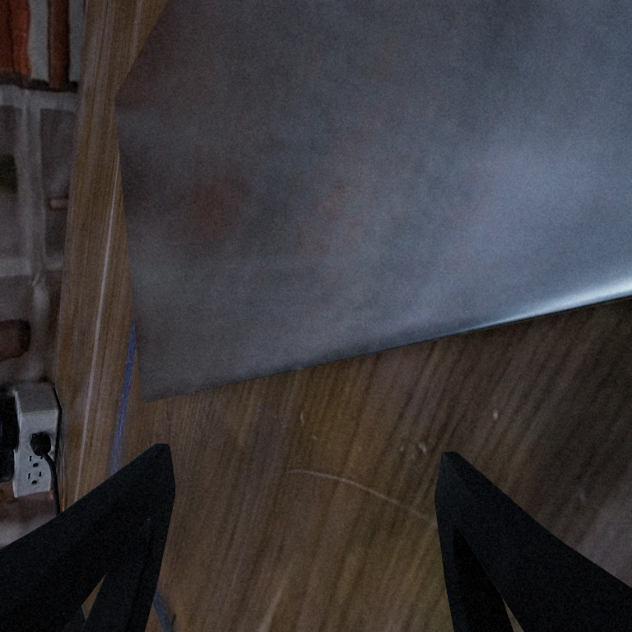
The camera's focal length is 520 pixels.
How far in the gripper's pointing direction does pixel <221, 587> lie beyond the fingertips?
approx. 5 inches
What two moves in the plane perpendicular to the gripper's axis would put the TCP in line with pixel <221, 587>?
2 inches to the left and 8 inches down
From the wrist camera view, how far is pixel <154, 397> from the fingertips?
approx. 10 inches
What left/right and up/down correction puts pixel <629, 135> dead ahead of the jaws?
3 inches to the right and 2 inches up
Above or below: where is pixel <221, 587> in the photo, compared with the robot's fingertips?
below
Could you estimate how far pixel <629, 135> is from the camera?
approx. 4 inches
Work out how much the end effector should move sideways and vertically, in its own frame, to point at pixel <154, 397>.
4 inches to the left and 5 inches down
